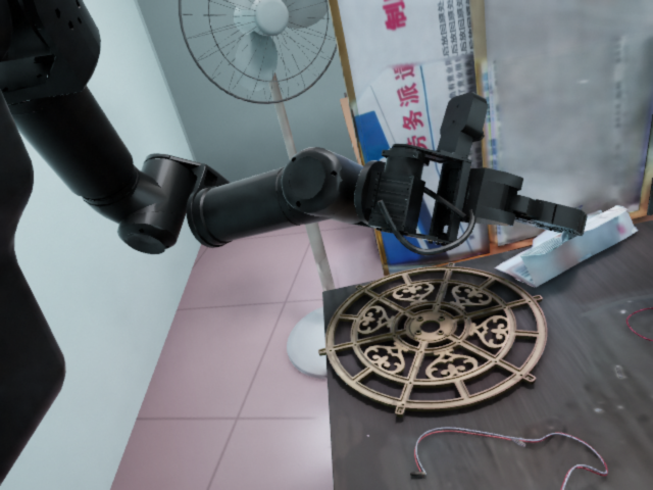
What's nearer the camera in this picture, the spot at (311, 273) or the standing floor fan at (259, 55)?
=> the standing floor fan at (259, 55)
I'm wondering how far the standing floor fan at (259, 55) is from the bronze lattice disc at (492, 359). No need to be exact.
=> about 96 cm
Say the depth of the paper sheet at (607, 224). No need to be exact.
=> about 69 cm
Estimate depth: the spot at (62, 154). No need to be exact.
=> about 53 cm
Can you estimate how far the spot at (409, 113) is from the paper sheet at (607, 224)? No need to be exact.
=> about 31 cm
